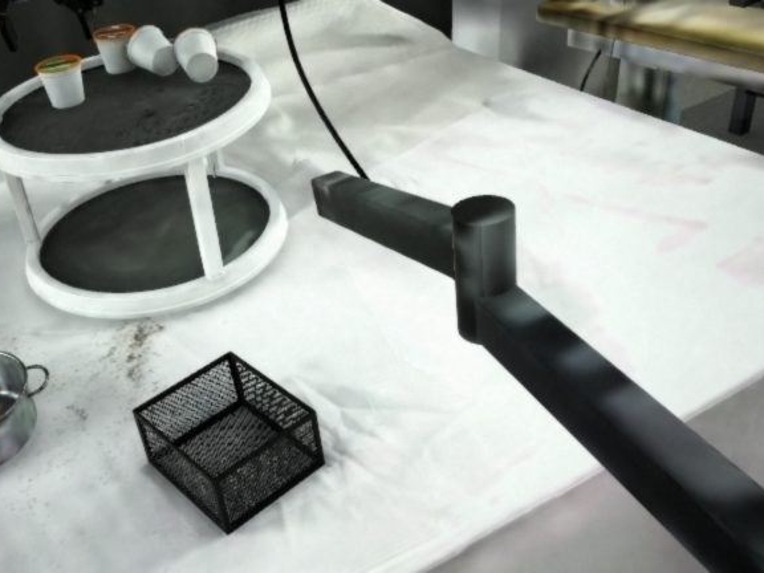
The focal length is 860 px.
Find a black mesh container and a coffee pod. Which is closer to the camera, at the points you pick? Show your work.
Black mesh container: pixel (139, 418), depth: about 67.2 cm
Coffee pod: pixel (109, 40), depth: about 96.0 cm
Compare the depths: 67.2 < 96.0
Closer: black mesh container
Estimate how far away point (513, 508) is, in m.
0.624
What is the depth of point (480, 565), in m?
0.611
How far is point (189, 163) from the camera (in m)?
0.798
